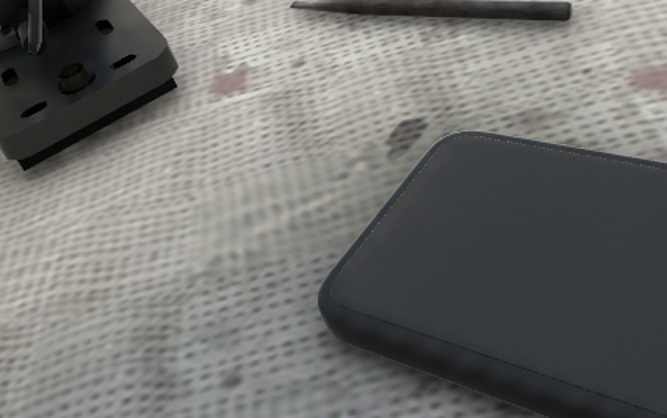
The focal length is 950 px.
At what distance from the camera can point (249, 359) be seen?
23.8cm

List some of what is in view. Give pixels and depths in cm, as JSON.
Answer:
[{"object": "thin dark scriber", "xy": [545, 8], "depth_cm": 30.4}]

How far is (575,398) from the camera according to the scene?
7.42 inches

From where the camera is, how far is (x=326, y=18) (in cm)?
35.6

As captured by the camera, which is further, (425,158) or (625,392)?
(425,158)

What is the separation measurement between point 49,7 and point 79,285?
14.4 centimetres

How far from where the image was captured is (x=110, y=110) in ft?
1.09

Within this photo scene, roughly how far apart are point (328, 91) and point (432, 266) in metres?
0.11

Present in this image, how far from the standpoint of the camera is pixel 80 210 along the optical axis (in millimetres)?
310

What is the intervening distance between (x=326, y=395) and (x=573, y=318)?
0.195ft

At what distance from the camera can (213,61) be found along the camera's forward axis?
0.36 meters

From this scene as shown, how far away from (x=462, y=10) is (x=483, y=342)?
151mm

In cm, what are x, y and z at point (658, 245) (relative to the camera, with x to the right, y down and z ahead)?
(7.1, 0.8, 21.0)

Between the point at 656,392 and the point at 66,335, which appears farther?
the point at 66,335

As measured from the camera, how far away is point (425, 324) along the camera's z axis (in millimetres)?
213

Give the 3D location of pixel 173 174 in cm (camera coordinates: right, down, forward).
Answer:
(-5.2, -1.1, 30.9)

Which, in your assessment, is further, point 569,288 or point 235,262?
point 235,262

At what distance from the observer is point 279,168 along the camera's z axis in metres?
0.29
